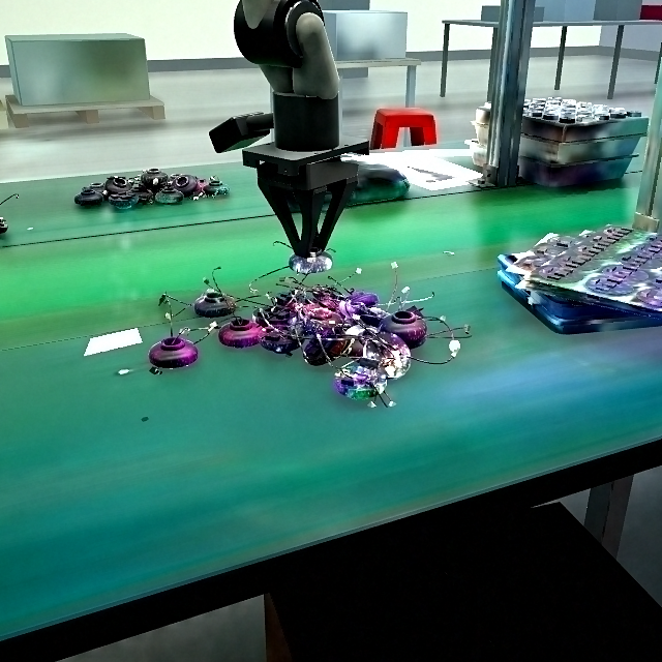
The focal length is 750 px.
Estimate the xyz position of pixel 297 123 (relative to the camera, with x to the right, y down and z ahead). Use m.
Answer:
(-0.028, -0.173, 0.625)

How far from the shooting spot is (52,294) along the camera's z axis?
2.609ft

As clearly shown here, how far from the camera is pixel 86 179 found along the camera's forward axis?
1.26 metres

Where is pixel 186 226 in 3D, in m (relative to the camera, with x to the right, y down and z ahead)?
(-0.196, -0.143, 1.023)

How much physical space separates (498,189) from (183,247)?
54.6 centimetres

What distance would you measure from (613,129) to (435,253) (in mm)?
500

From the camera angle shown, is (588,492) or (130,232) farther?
(588,492)

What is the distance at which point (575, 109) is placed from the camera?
127.2 cm

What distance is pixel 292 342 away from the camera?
654 mm

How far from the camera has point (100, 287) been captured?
2.674 feet

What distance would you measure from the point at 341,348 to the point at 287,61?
233 millimetres

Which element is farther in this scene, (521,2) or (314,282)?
(521,2)

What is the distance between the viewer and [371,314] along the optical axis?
66.8 cm

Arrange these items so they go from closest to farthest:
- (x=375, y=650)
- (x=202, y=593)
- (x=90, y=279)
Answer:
(x=202, y=593), (x=375, y=650), (x=90, y=279)

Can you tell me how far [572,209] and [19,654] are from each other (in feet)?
3.13

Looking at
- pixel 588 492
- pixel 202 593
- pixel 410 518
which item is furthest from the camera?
pixel 588 492

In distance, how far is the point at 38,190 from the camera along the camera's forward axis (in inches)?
46.94

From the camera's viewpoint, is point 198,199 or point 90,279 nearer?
point 90,279

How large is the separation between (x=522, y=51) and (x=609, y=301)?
2.029ft

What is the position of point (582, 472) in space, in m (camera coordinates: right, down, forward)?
(0.177, 0.099, 0.529)

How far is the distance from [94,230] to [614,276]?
65.9 centimetres

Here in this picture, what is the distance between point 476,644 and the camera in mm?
718

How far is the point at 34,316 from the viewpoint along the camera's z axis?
2.438ft
